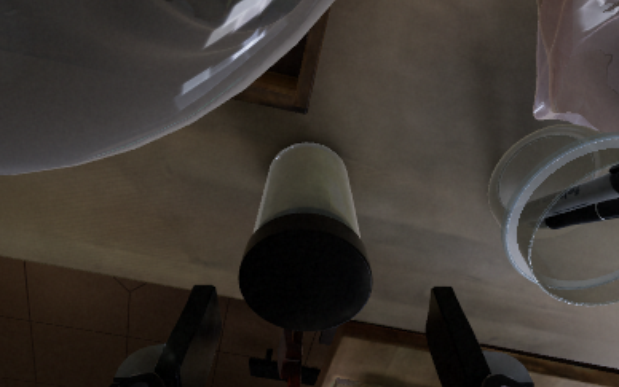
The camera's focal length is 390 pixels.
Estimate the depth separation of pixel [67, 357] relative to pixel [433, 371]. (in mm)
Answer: about 1229 mm
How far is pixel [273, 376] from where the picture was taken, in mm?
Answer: about 1523 mm
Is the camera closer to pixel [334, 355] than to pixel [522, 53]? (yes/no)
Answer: no
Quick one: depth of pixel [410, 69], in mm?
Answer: about 214 mm
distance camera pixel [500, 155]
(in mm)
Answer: about 236 mm
